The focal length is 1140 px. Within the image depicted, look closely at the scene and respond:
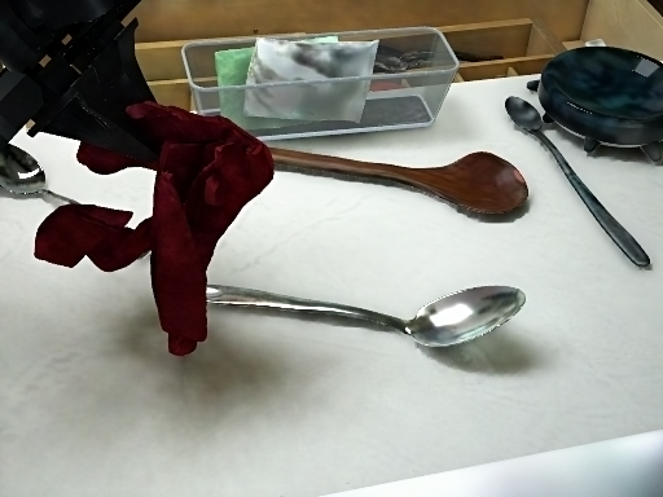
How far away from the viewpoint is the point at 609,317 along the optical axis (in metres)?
0.840

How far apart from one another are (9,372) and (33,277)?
0.092 metres

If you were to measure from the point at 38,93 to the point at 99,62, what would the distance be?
0.079 m

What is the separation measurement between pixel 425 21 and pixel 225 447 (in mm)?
859

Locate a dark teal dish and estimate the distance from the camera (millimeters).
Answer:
[598, 95], 1021 millimeters

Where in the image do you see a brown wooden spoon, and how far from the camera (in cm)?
[479, 184], 94.7 cm

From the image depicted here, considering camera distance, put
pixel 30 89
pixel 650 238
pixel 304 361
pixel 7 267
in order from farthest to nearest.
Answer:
pixel 650 238 > pixel 7 267 > pixel 304 361 > pixel 30 89

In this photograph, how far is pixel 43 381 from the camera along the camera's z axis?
0.758m

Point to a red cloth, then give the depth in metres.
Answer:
(214,165), 0.681 metres

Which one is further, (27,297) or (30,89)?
(27,297)

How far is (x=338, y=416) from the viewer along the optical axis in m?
0.753

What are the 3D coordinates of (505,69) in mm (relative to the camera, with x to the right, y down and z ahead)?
(209, -215, 1373)

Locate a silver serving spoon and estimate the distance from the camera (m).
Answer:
[451,325], 0.814 m

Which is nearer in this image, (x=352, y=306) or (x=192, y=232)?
(x=192, y=232)

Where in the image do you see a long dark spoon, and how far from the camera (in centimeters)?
(526, 115), 102.4 centimeters

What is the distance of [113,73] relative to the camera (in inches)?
28.05

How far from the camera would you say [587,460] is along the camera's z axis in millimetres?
306

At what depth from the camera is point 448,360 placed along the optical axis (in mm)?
797

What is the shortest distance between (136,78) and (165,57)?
2.117ft

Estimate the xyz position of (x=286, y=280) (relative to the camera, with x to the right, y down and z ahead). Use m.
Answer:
(-0.033, 0.024, 0.847)

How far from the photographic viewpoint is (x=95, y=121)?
0.700 metres

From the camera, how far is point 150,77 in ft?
4.452
